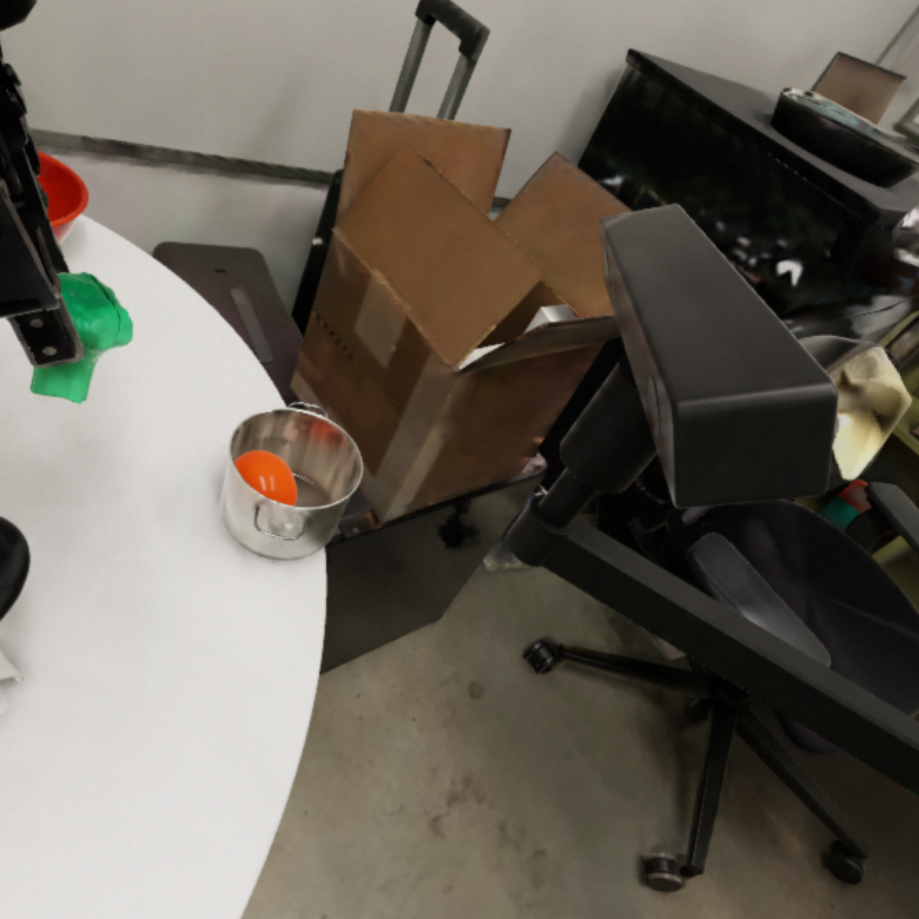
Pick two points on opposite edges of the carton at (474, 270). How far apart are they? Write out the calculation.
Physical size ~ 50.6 cm
Edge pixels: (421, 508), (507, 128)
Size in pixels = sqrt((507 - 421)**2 + (508 - 128)**2) = 390 px
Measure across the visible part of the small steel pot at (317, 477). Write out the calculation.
Physical size ~ 8.7 cm
Edge pixels: (226, 471), (353, 491)
Size in pixels = sqrt((353 - 226)**2 + (491 - 471)**2) = 129 px
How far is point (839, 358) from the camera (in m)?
1.080
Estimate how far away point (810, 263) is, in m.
1.106
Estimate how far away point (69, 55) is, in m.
0.982
